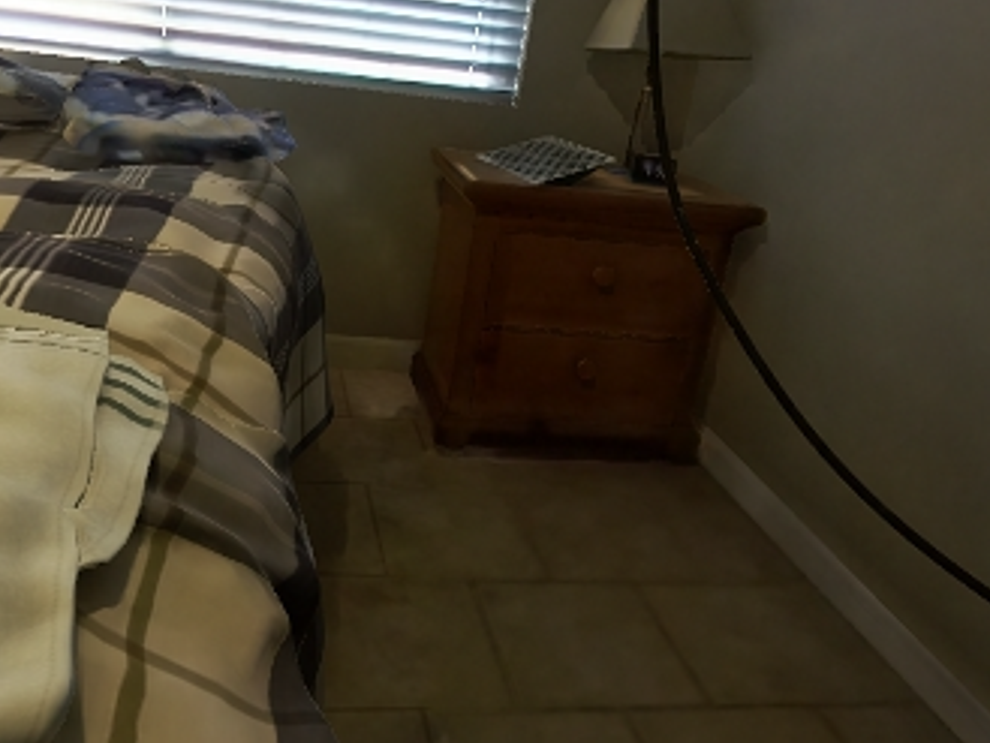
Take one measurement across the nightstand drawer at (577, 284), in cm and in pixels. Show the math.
Real size ≈ 47.6 cm
Edges: (491, 277), (700, 295)
Size in the image = sqrt((700 - 491)^2 + (295 - 277)^2) = 210 px
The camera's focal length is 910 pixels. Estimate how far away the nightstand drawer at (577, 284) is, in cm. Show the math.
Distance from the camera = focal length * real size / size in the image = 910 * 47.6 / 210 = 206.3 cm
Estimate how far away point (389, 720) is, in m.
1.245
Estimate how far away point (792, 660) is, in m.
1.480
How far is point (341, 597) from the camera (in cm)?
149.3
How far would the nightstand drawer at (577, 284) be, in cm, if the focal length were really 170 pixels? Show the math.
Distance from the camera = focal length * real size / size in the image = 170 * 47.6 / 210 = 38.5 cm
